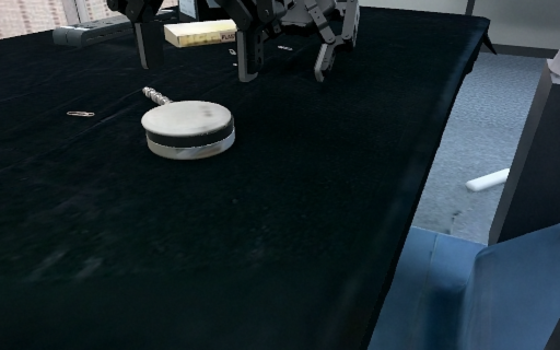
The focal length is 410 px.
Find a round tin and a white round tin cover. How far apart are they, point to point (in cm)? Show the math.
Round tin: at (182, 148), depth ~ 31.9 cm
White round tin cover: at (189, 113), depth ~ 34.4 cm
Difference in the image plane ~ 3.1 cm
Depth difference = 34.4 - 31.9 = 2.5 cm
Distance = sqrt(difference in the image plane**2 + depth difference**2) = sqrt(3.1**2 + 2.5**2) = 4.0 cm
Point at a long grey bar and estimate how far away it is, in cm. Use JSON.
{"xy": [62, 33], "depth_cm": 65.6}
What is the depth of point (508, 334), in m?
0.452
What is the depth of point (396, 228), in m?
0.251
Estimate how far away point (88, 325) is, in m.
0.186
